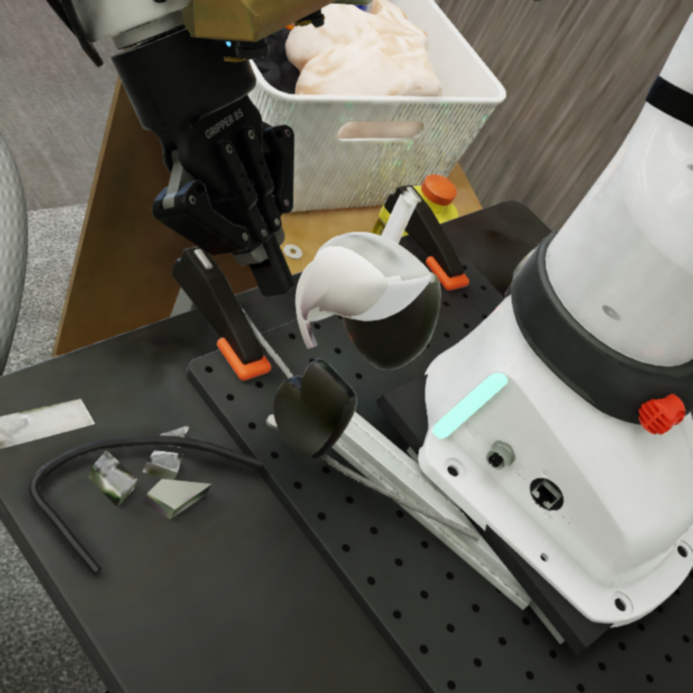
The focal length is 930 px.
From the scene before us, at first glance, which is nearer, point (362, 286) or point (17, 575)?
point (362, 286)

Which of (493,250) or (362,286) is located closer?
(362,286)

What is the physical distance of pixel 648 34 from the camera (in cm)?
110.1

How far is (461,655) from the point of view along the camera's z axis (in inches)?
21.92

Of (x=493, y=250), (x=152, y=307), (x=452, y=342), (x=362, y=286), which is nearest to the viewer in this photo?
(x=362, y=286)

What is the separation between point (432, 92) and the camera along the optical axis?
0.883 m

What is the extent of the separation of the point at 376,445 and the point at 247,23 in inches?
11.26

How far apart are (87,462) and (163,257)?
0.935 m

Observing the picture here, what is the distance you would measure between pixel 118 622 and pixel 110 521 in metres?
0.061

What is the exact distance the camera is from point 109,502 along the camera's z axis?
0.545 metres

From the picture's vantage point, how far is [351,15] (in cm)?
91.3

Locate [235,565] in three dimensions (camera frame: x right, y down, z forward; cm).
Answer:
(-6.6, 13.0, 55.0)

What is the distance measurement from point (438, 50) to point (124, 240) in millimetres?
596

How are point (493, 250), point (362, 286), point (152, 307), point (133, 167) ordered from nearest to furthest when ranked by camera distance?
point (362, 286) → point (493, 250) → point (133, 167) → point (152, 307)

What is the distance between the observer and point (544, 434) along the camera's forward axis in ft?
1.836

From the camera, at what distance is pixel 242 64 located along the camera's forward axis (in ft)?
1.766

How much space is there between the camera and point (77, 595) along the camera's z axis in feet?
1.648

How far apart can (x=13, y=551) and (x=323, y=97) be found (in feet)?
2.815

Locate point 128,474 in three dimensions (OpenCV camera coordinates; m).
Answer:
(-0.129, 0.076, 0.547)

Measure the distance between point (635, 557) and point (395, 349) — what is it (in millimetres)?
219

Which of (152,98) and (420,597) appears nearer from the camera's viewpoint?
(152,98)

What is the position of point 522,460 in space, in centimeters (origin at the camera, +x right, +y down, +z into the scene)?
(11.0, 7.1, 57.9)

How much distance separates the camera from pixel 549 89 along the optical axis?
4.070 feet
